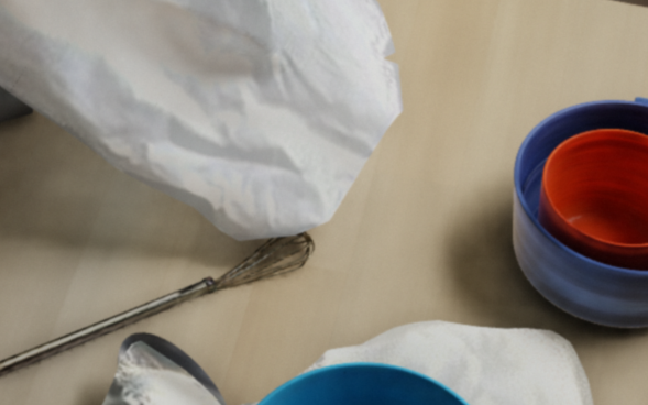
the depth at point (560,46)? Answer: 111.7 cm.
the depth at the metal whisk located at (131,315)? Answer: 97.0 cm.
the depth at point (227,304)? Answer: 98.5 cm.
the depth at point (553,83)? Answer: 109.8 cm.
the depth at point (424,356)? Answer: 95.5 cm.
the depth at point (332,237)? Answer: 101.7 cm.
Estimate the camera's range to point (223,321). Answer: 97.8 cm.
